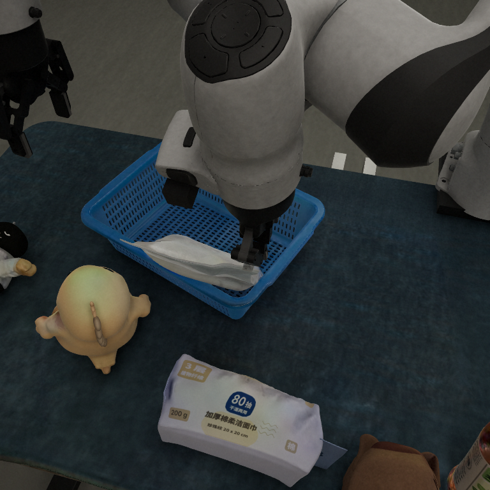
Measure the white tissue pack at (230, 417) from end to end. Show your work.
Real size ≈ 23.4 cm
Opposite edges: (163, 393), (340, 457)
Apparent size = √((340 - 163)² + (457 - 393)²) = 188 px
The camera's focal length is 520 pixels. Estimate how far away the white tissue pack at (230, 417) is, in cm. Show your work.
Depth = focal length × real size / apparent size = 520 × 23.4 / 188 = 64.7 cm
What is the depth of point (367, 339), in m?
0.844
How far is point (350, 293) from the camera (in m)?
0.902
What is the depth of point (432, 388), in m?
0.790
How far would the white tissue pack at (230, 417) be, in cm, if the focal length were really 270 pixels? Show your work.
Depth = focal length × real size / apparent size = 270 × 23.4 / 188 = 33.6 cm
